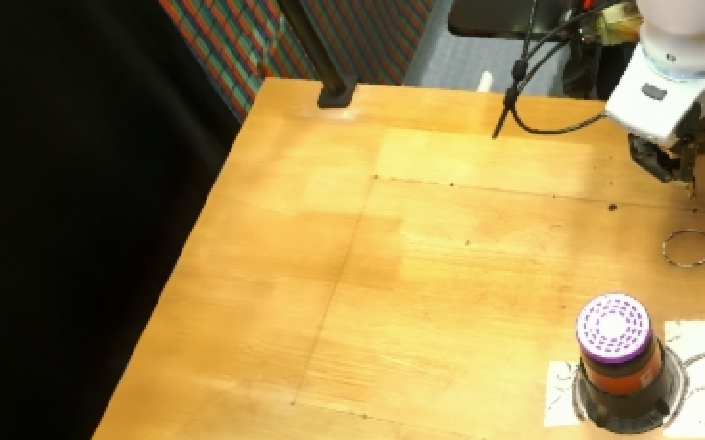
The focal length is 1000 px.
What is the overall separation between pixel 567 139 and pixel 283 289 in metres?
0.380

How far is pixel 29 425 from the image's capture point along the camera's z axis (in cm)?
113.6

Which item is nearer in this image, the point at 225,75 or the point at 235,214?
the point at 235,214

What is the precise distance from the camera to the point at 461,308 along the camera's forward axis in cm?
109.3

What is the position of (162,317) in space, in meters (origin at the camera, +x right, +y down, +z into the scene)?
(-0.228, 0.119, 1.227)

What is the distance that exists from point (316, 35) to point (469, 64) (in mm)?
1280

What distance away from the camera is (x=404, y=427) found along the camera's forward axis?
1038 millimetres

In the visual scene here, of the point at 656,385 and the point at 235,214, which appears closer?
the point at 656,385

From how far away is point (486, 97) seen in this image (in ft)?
4.098

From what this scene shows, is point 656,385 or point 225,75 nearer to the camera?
point 656,385

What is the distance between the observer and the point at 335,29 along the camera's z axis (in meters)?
2.049

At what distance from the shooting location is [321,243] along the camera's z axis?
120.9 cm

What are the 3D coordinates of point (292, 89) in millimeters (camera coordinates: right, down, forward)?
(-79, -176, 1370)

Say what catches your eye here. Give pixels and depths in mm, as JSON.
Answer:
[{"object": "black round holder", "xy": [677, 412], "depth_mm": 944}, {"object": "dark jar", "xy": [600, 377], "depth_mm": 895}]

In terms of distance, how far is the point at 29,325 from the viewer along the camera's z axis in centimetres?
115.4

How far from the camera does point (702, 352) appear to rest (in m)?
0.970

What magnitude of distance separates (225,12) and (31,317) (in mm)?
756

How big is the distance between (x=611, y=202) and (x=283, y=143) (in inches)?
17.54
